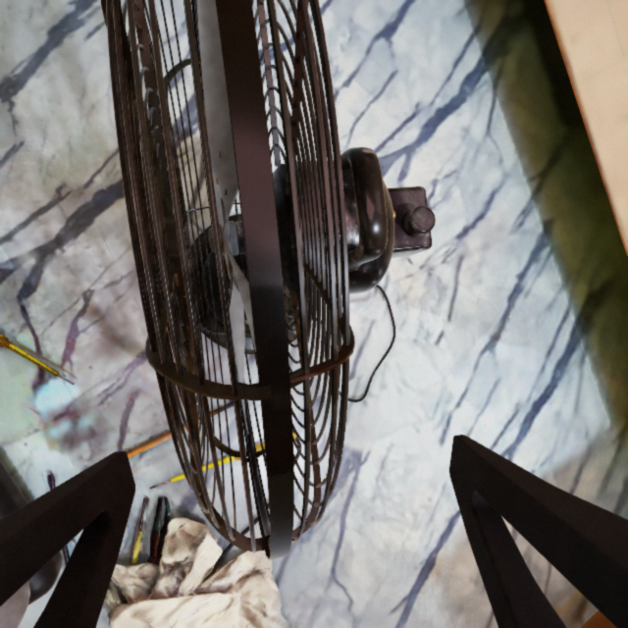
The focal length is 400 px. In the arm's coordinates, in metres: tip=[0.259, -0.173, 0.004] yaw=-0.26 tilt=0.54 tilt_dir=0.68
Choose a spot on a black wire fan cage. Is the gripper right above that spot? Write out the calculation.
Black wire fan cage: at (163, 279)
Spot straight below the gripper: (272, 439)
Offset right in the picture ~ -0.032 m
Offset up in the picture ~ 0.055 m
Picture right, in the arm's axes = (cos(yaw), sin(yaw)) = (cos(-0.26), sin(-0.26)) = (0.966, -0.257)
Picture up, in the arm's axes = (-sin(yaw), cos(yaw)) = (0.257, 0.966)
Move = offset right * picture right + offset up * picture up = -0.032 * (0.966, -0.257) + 0.055 * (0.257, 0.966) = (-0.017, 0.061) m
Target = tip + move = (0.259, -0.173) + (-0.017, 0.061) = (0.242, -0.112) m
Distance to move = sqrt((-0.017)**2 + 0.061**2) = 0.063 m
Lined up (within 0.02 m)? 0.063 >= 0.02, so no
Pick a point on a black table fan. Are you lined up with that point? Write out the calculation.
Black table fan: at (286, 228)
Spot straight below the gripper: (272, 439)
Offset right in the picture ~ 0.055 m
Offset up in the picture ~ 0.109 m
Picture right, in the arm's axes = (cos(yaw), sin(yaw)) = (cos(-0.26), sin(-0.26)) = (0.966, -0.257)
Picture up, in the arm's axes = (-sin(yaw), cos(yaw)) = (0.257, 0.966)
Move = offset right * picture right + offset up * picture up = 0.055 * (0.966, -0.257) + 0.109 * (0.257, 0.966) = (0.081, 0.091) m
Target = tip + move = (0.259, -0.173) + (0.081, 0.091) = (0.340, -0.082) m
Distance to move = sqrt(0.081**2 + 0.091**2) = 0.122 m
Lined up (within 0.02 m)? 0.122 >= 0.02, so no
